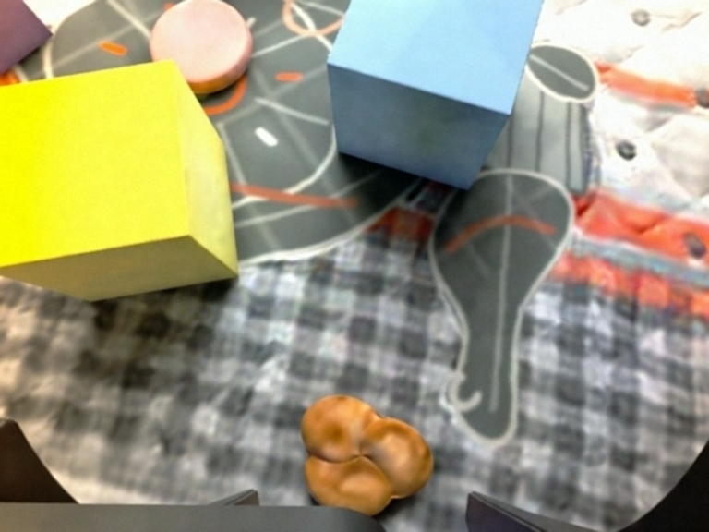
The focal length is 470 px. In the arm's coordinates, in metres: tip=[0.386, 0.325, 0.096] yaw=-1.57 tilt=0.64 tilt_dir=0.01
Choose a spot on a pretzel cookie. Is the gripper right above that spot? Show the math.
Pretzel cookie: at (358, 455)
Where the gripper would land: (362, 492)
Offset right in the picture ≈ -0.001 m
Offset up in the picture ≈ 0.011 m
Picture right, in the arm's axes = (cos(yaw), sin(yaw)) = (cos(-1.57), sin(-1.57)) = (0.001, -1.000)
Picture up, in the arm's axes = (-sin(yaw), cos(yaw)) = (1.000, 0.001)
Move = offset right × picture right + offset up × picture up = -0.001 × (0.001, -1.000) + 0.011 × (1.000, 0.001) = (0.011, 0.001) m
New position = tip + move = (0.386, 0.325) + (0.011, 0.001) = (0.397, 0.326) m
Distance to move = √(0.011² + 0.001²) = 0.011 m
Lined up (within 0.02 m)? 0.011 < 0.02, so yes
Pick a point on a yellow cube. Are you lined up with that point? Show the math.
Yellow cube: at (113, 169)
Where the gripper would land: (362, 492)
Offset right in the picture ≈ -0.076 m
Offset up in the picture ≈ 0.099 m
Picture right, in the arm's axes = (cos(yaw), sin(yaw)) = (cos(-1.57), sin(-1.57)) = (0.001, -1.000)
Picture up, in the arm's axes = (-sin(yaw), cos(yaw)) = (1.000, 0.001)
Move = offset right × picture right + offset up × picture up = -0.076 × (0.001, -1.000) + 0.099 × (1.000, 0.001) = (0.099, 0.076) m
New position = tip + move = (0.386, 0.325) + (0.099, 0.076) = (0.485, 0.401) m
Distance to move = √(0.099² + 0.076²) = 0.125 m
Lined up (within 0.02 m)? 0.125 ≥ 0.02, so no
